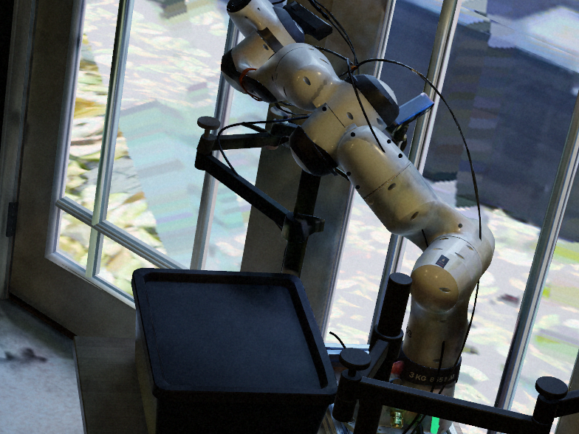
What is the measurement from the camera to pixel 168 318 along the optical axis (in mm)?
3105

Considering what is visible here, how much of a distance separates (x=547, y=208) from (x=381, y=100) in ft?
1.965

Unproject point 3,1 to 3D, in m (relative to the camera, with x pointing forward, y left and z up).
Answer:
(4.364, 0.745, 0.560)

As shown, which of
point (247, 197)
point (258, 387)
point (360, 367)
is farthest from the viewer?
point (247, 197)

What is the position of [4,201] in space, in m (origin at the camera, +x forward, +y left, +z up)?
(4.572, 0.775, 0.043)

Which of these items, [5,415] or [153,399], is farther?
[5,415]

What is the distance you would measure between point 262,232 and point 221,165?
624 millimetres

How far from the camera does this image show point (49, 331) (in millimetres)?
4605

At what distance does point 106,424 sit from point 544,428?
0.952m

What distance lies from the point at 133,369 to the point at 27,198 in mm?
1379

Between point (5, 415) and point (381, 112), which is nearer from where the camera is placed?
point (381, 112)

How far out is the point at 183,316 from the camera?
312.0cm

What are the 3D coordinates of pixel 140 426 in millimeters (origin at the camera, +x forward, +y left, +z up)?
(3089, 274, -386)

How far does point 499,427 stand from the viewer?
246.2 centimetres

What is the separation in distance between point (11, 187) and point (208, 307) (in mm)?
1525

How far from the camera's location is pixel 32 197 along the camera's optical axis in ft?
14.778

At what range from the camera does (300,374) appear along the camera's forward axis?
3.015 meters

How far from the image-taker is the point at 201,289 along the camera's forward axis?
321.4 cm

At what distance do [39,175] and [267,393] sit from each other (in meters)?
1.717

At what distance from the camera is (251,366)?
3011 millimetres

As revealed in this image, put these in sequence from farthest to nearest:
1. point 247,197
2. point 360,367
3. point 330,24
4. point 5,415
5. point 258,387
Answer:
point 5,415
point 330,24
point 247,197
point 258,387
point 360,367

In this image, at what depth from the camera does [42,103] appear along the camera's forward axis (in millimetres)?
4372

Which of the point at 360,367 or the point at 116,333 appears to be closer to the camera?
the point at 360,367
